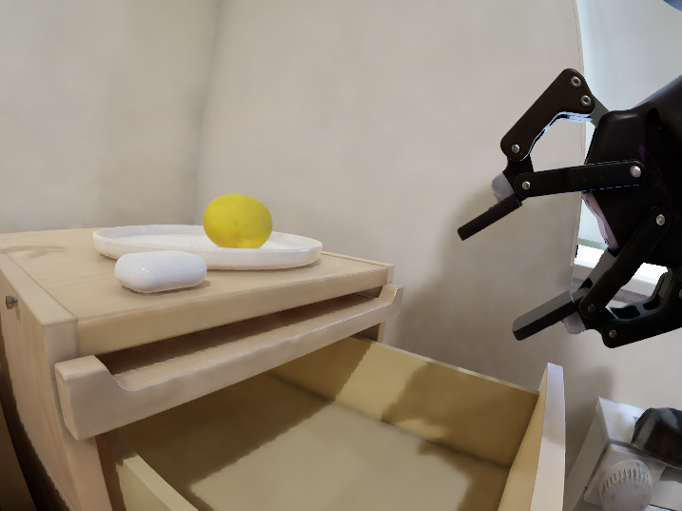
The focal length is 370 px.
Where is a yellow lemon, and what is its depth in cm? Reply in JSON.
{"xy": [238, 223], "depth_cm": 33.6}
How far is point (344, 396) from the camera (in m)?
0.473
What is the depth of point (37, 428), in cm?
22.2
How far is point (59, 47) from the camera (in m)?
0.481
